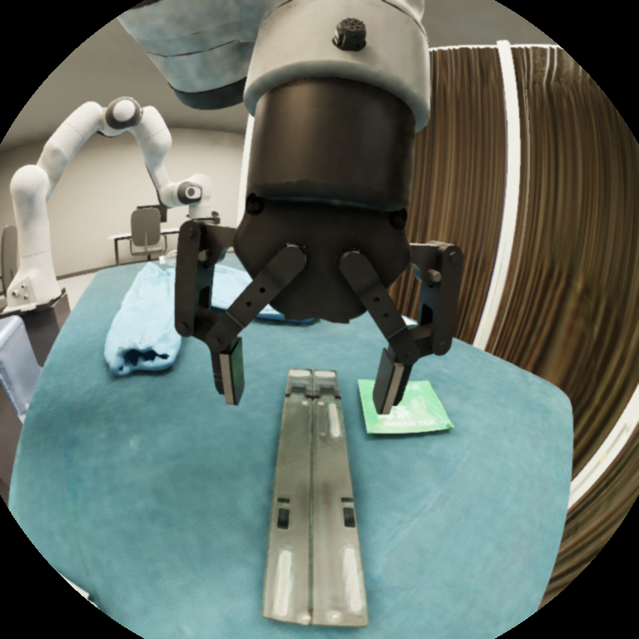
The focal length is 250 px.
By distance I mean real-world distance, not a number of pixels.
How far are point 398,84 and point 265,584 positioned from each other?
238 mm

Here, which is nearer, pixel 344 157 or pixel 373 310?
pixel 344 157

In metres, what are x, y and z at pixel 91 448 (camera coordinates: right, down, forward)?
(-0.213, 0.121, 0.143)

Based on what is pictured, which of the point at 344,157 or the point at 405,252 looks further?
the point at 405,252

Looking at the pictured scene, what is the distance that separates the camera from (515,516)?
0.119 metres

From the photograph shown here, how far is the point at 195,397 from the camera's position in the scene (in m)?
0.246

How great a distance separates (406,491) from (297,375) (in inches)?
6.66

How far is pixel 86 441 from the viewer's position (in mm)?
147

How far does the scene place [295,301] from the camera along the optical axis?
0.114 metres

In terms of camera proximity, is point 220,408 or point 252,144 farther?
point 220,408

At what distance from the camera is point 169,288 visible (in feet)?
1.692

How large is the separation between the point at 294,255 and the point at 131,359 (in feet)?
1.075

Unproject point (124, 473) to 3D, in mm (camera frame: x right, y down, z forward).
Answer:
(-163, 129, 137)

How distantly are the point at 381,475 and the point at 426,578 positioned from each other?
9.9 centimetres

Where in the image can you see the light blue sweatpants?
(139, 336)

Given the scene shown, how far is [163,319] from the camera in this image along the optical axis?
35.4cm

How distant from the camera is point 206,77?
10.1 centimetres

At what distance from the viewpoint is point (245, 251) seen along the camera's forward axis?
0.345ft
